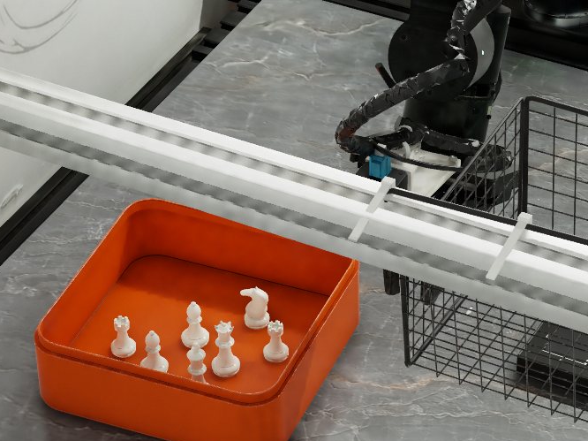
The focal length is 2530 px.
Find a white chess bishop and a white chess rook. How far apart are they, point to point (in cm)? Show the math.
White chess bishop: pixel (195, 311), depth ≈ 180.8 cm
White chess rook: pixel (274, 347), depth ≈ 180.3 cm
Gap in the image plane ≈ 6.1 cm
Depth gap = 180.8 - 180.3 = 0.5 cm
Straight-line distance = sqrt(gap in the image plane^2 + depth gap^2) = sqrt(6.1^2 + 0.5^2) = 6.1 cm
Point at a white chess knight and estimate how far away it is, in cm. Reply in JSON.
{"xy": [252, 317], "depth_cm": 183.4}
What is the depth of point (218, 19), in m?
2.285
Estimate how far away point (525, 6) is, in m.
2.096
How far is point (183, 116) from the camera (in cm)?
205.9
